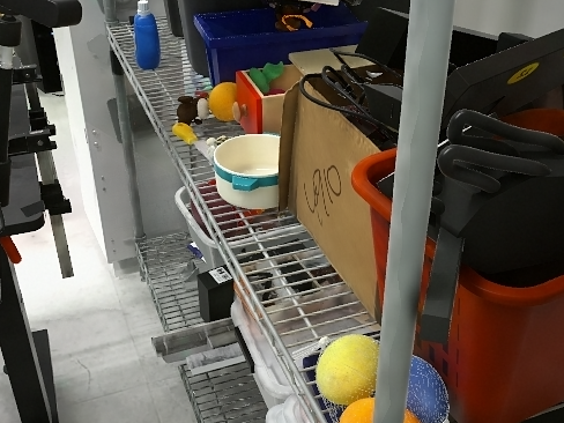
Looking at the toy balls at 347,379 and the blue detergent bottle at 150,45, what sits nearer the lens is the toy balls.
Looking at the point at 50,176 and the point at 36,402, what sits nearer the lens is the point at 50,176.
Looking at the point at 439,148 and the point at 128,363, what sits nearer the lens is the point at 439,148.
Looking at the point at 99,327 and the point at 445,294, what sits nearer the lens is the point at 445,294.
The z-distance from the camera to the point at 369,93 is eighty centimetres.
